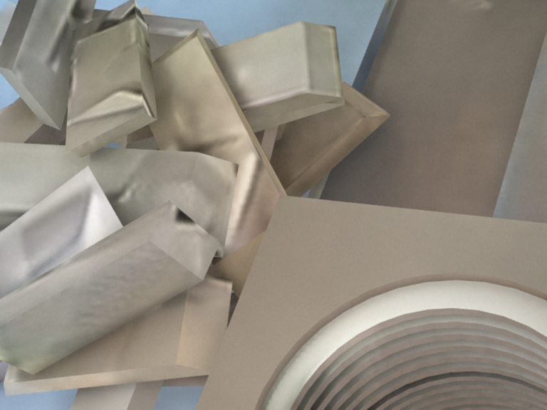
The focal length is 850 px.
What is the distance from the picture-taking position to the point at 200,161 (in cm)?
27.8

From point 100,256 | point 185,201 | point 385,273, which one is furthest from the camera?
point 185,201

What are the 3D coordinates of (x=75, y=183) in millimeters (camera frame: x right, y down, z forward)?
(-63, -7, 270)

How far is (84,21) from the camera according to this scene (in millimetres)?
364

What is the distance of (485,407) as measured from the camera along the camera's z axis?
0.237 metres

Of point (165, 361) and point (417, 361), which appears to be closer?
point (417, 361)

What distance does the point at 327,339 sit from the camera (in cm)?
21.1

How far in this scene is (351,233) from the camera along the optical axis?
0.222 m

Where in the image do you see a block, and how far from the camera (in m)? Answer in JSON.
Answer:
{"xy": [273, 79], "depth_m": 0.300}

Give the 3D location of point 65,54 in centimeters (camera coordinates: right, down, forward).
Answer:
(-8.3, -6.0, 33.9)

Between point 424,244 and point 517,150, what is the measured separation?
11.4cm

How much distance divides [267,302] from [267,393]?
0.024 m

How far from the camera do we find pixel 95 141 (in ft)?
0.911

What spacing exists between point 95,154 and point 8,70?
4.6cm

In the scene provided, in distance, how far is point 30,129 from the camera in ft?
1.074

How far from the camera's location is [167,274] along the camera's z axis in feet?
0.856

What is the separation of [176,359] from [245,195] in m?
0.059

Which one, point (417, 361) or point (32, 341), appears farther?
point (32, 341)
